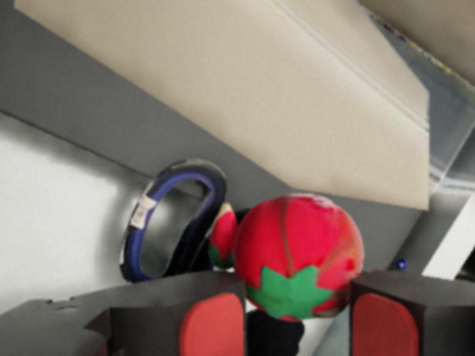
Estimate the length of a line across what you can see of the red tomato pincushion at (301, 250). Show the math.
Real size ≈ 4.6 cm
Edge pixels: (256, 307), (338, 206)
Size in pixels = √((338 - 256)² + (307 - 206)²) = 130 px
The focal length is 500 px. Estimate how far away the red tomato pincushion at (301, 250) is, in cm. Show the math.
Distance from the camera = focal length · real size / size in pixels = 500 · 4.6 / 130 = 17.7 cm
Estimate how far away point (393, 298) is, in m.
0.15
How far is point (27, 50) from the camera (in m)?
0.18
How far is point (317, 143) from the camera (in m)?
0.16
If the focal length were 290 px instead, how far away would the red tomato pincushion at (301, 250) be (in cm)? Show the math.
Distance from the camera = focal length · real size / size in pixels = 290 · 4.6 / 130 = 10.3 cm
